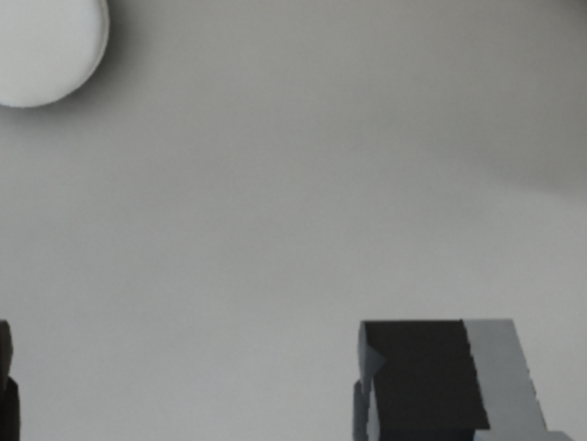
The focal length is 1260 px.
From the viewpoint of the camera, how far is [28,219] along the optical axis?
228mm

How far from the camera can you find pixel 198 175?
0.751ft

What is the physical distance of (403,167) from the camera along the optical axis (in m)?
0.231

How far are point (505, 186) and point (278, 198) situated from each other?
4.2 cm

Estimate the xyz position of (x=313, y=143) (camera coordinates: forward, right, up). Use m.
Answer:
(0.229, 0.004, 0.014)

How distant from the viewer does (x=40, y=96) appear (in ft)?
0.702

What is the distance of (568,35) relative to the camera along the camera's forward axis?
8.99 inches

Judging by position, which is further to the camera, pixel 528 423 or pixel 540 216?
pixel 540 216

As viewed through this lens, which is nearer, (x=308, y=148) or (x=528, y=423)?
(x=528, y=423)

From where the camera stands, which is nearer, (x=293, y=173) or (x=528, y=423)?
(x=528, y=423)

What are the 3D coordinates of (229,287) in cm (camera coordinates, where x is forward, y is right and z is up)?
(23.3, -1.2, -1.2)

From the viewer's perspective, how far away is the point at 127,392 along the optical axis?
236mm

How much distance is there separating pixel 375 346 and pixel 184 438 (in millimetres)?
128

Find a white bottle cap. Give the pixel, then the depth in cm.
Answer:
(20,41), 21.2 cm

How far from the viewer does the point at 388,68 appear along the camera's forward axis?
22.7cm

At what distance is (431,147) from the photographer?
9.08 inches

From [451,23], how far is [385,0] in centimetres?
1.3

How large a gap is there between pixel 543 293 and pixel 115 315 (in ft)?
0.261
